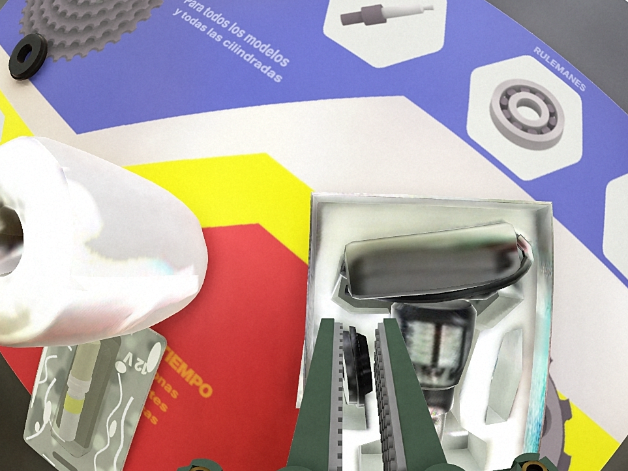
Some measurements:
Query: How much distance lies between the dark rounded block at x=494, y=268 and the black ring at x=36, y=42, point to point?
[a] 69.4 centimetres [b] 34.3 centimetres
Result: [b]
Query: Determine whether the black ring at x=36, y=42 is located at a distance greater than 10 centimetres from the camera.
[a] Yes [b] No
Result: [a]
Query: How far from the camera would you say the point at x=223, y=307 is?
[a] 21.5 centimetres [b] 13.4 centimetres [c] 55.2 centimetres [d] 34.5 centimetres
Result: [a]
